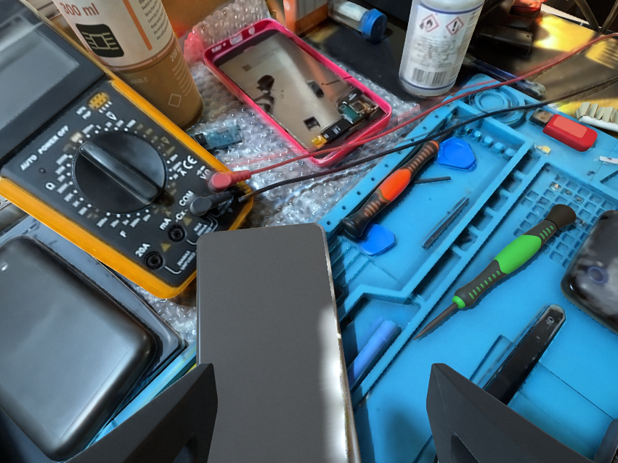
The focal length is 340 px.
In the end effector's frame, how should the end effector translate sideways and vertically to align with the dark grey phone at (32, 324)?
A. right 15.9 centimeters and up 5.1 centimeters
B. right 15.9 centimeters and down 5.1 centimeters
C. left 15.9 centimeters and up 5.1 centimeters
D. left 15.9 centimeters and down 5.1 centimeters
D.
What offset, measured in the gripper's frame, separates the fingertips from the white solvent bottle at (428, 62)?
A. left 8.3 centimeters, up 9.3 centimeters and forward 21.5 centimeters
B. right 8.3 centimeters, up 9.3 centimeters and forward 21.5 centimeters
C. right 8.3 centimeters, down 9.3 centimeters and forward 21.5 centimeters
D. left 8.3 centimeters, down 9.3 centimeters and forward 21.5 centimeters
B.
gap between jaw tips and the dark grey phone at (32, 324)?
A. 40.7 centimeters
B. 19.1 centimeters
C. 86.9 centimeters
B.
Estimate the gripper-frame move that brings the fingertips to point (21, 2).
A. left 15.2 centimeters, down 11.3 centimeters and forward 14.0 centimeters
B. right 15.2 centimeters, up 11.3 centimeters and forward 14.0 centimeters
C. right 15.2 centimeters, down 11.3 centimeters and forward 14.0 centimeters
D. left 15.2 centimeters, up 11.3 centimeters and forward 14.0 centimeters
D.
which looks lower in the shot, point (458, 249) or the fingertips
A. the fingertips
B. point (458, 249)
A.
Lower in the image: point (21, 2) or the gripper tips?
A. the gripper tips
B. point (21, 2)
A.
